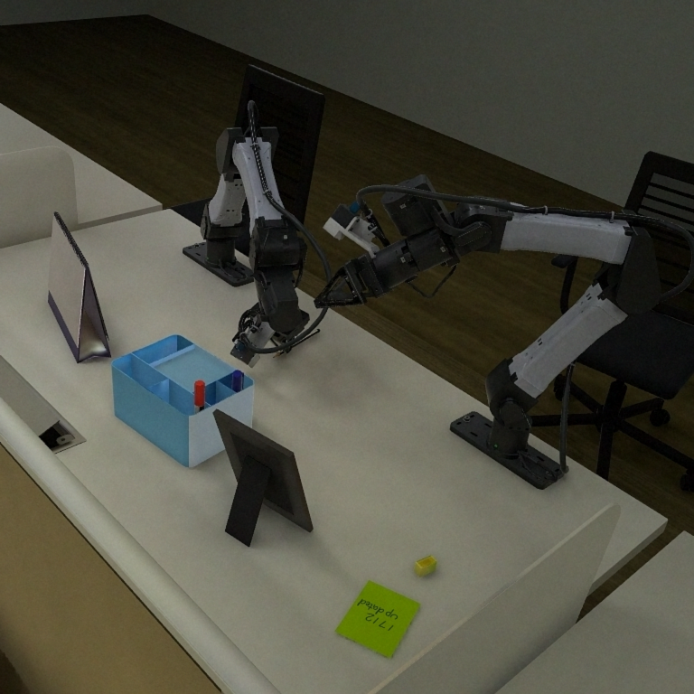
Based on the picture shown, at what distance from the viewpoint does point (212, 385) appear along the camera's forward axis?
54.71 inches

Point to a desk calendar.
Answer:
[73, 284]

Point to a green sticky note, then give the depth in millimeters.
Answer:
[378,619], 1141 millimeters

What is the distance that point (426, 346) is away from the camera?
357.6 cm

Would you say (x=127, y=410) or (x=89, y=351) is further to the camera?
(x=89, y=351)

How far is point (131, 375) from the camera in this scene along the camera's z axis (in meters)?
1.456

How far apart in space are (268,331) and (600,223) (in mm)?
604

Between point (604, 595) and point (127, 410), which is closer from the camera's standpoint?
point (127, 410)

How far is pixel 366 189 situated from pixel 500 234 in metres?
0.199

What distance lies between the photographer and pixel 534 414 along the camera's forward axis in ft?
10.639

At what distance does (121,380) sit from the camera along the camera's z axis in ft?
4.580

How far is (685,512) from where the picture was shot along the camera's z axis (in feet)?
9.362

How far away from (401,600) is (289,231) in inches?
24.64

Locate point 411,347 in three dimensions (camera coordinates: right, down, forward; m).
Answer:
(0.261, 0.002, 3.558)

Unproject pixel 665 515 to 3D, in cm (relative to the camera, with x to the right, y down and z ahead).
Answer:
(102.3, 54.1, 283.3)

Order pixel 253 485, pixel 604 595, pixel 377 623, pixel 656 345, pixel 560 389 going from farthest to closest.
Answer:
pixel 560 389 > pixel 656 345 > pixel 604 595 > pixel 253 485 > pixel 377 623

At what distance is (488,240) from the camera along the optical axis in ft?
4.015

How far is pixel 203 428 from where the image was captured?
1342 mm

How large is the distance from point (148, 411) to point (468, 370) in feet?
7.283
